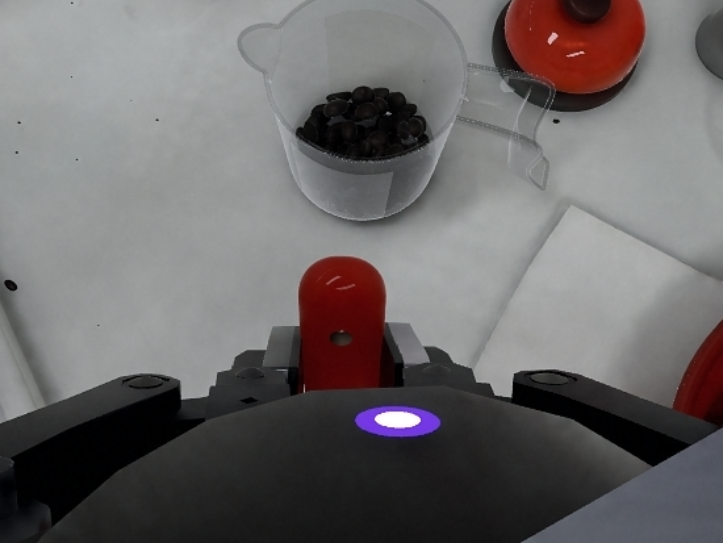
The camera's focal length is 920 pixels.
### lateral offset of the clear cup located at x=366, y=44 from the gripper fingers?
1.6 cm right

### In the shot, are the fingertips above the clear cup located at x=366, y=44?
No

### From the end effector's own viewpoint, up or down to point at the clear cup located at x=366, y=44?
Up

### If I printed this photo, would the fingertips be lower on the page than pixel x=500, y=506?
No

